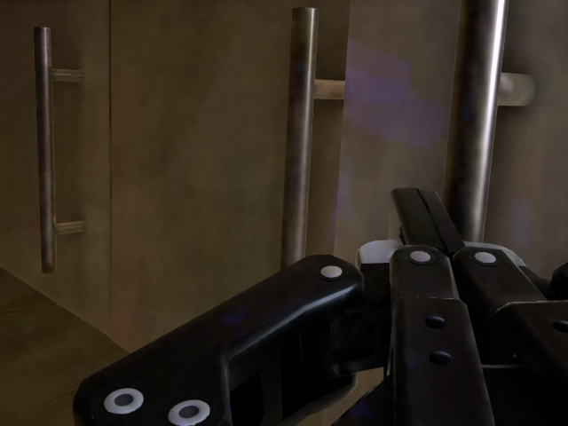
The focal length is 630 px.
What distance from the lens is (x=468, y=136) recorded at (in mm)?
162

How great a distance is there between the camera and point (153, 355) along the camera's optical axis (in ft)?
0.315

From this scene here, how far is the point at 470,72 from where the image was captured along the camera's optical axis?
0.159 metres

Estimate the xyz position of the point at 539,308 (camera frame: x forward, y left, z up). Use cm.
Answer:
(9.9, -4.1, -1.5)

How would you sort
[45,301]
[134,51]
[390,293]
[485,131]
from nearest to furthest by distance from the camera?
[390,293] → [485,131] → [134,51] → [45,301]

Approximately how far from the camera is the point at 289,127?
288 millimetres

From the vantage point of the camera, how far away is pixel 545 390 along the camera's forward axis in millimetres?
89

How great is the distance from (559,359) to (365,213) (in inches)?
5.78

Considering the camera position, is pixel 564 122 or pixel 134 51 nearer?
pixel 564 122

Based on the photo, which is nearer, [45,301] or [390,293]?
[390,293]

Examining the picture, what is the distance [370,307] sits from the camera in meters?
0.119

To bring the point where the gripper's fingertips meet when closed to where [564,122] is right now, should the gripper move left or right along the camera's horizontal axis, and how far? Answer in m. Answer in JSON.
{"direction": "right", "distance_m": 0.045}

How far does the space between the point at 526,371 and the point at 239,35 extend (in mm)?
301

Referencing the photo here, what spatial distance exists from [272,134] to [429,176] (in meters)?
0.154

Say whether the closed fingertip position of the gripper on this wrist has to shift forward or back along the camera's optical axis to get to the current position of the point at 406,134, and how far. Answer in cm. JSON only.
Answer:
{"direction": "forward", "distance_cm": 4.5}

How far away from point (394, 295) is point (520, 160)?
0.095 m

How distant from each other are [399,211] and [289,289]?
0.049 metres

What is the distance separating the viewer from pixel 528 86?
0.576 feet

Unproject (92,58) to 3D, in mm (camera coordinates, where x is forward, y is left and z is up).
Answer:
(491, 150, 121)

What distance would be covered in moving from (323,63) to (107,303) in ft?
0.985

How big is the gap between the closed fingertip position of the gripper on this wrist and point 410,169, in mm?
50

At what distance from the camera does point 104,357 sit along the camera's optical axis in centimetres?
97.9

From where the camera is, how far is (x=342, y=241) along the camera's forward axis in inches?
9.54

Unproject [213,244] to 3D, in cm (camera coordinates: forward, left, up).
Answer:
(40.0, 4.5, -2.0)

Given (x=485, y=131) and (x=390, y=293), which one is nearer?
(x=390, y=293)

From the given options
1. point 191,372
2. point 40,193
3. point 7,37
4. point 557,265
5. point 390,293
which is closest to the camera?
point 191,372

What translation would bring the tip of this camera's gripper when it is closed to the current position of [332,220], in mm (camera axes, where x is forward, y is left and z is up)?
(153, 9, -2)
